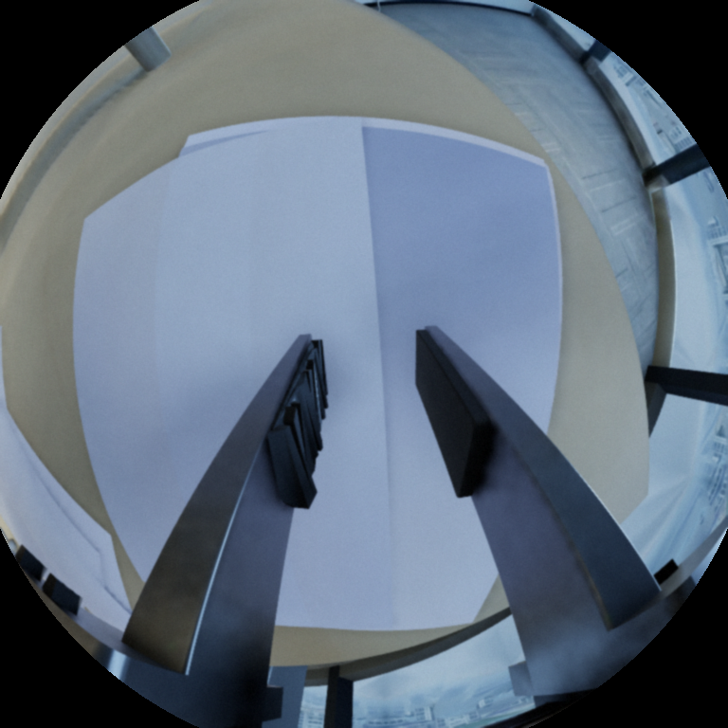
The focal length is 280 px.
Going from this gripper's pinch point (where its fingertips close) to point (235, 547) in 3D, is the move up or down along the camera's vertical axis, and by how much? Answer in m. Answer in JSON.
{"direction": "down", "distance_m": 0.021}

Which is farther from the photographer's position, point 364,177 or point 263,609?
point 364,177

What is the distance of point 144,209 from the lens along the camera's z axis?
3.99 inches

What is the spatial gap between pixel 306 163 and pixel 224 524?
134 millimetres

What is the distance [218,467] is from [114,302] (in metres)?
0.151

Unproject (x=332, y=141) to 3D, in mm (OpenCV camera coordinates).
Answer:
(-15, -105, 100)

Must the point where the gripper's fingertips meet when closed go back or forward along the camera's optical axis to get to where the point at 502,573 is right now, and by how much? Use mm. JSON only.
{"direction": "back", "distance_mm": 56}

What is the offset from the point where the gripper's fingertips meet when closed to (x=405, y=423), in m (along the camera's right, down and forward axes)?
(0.015, 0.025, 0.025)

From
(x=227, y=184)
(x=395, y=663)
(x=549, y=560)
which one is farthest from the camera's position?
(x=395, y=663)

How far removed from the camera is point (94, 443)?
11.7cm

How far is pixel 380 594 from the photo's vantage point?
4.62 inches

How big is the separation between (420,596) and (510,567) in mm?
142

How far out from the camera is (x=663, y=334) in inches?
32.26

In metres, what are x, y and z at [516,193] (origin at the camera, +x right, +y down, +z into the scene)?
(0.075, -0.084, 0.104)

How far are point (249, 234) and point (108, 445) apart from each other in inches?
6.06

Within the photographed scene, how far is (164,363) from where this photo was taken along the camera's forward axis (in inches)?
4.14

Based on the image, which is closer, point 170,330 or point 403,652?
point 170,330

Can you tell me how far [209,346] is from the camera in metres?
0.106

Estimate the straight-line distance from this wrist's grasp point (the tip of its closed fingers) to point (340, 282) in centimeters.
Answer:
3.9

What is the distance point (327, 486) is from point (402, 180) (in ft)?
0.456

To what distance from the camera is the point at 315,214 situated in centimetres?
10.3

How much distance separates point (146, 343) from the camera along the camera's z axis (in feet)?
0.345

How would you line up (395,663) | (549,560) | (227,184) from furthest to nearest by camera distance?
(395,663), (227,184), (549,560)

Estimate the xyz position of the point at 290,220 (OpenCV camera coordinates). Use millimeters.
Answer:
(-31, -61, 103)

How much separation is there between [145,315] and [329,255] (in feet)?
0.315

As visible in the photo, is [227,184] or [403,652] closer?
[227,184]

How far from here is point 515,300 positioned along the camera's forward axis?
10.7 cm
